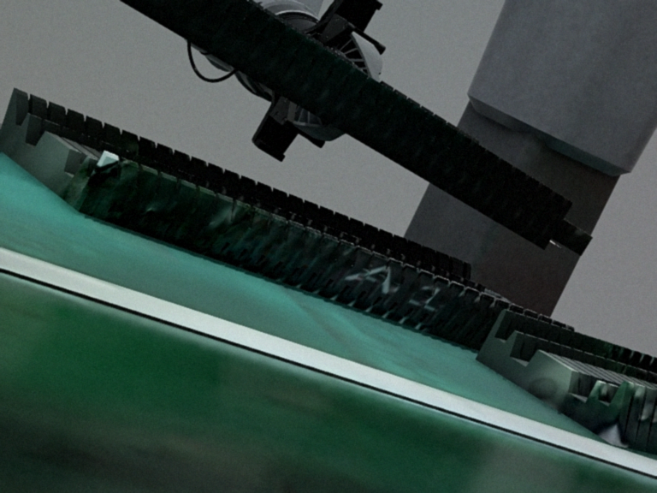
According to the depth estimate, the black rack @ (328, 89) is 1.3 m from the camera.
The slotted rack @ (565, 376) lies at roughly 1.3 m from the camera.
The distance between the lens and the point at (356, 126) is 1.3 m.
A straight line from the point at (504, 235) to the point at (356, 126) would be 0.4 m long.
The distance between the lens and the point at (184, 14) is 1.2 m.
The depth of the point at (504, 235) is 1.7 m.
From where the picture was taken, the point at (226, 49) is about 1.2 m away.
